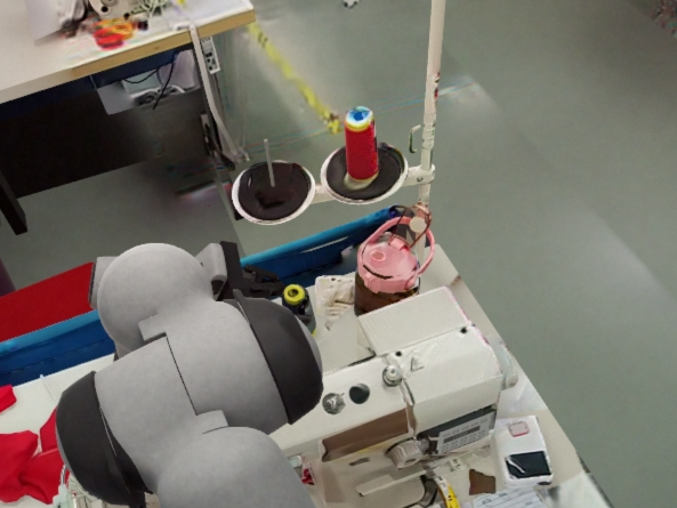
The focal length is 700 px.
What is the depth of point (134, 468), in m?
0.506
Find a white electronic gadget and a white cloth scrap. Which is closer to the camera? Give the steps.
White electronic gadget: pixel (525, 466), depth ≈ 98.0 cm
White cloth scrap: pixel (331, 296), depth ≈ 121.0 cm
Depths: 98.0 < 121.0
Closer: white electronic gadget
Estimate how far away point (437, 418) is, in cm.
90.1
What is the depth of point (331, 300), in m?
1.210
